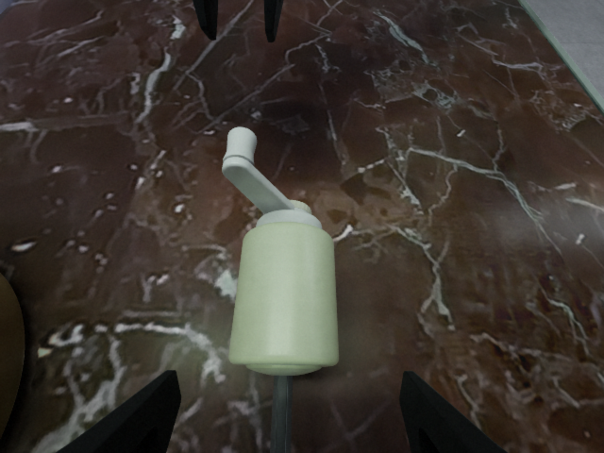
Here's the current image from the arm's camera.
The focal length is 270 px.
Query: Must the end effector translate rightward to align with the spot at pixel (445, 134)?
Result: yes
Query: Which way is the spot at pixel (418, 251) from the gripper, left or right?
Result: right
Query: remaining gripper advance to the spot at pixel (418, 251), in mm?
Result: approximately 120 mm
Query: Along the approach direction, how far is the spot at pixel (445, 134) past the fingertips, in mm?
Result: approximately 211 mm
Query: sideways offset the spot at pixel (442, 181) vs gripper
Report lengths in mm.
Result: right 127 mm
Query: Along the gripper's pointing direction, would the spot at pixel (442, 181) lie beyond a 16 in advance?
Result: no
